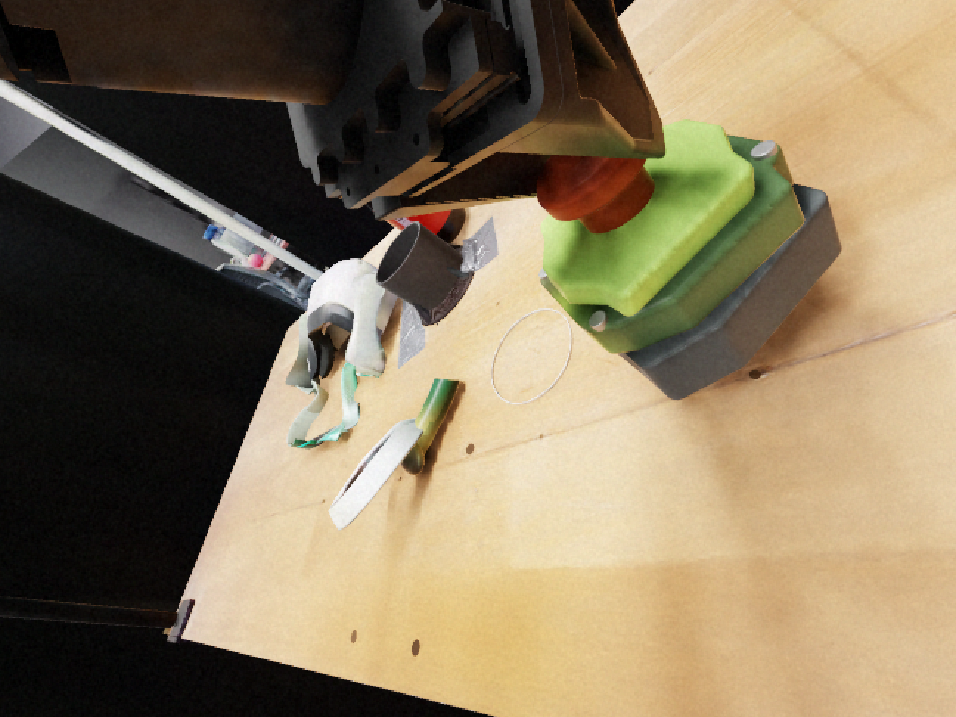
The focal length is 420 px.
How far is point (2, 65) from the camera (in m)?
0.069
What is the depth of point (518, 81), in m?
0.080
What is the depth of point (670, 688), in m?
0.170
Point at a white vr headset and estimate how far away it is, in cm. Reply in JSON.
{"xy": [322, 329], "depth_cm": 60.2}
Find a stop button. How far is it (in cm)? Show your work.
Position in the image: (654, 269)
Opposite edges: (587, 333), (751, 138)
Size in the image = sqrt((751 - 587)^2 + (333 - 138)^2) = 255 px
True size ≈ 8.9 cm
Distance from the camera = focal length * true size / size in the image = 420 * 8.9 / 255 = 14.7 cm
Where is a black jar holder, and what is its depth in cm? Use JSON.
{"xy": [444, 266], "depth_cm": 43.7}
